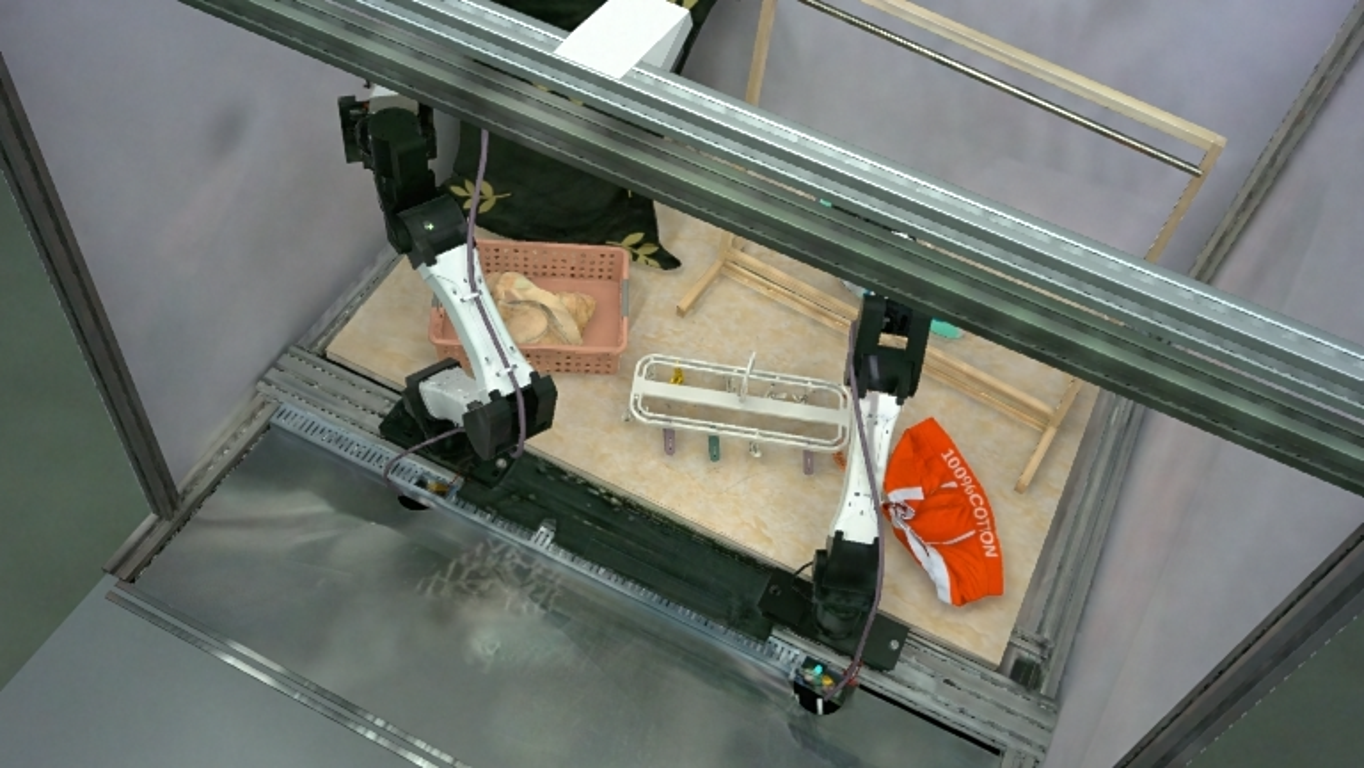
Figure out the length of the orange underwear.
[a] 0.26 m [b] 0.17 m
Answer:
[a]
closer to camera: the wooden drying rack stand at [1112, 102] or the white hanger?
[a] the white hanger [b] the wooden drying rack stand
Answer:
[b]
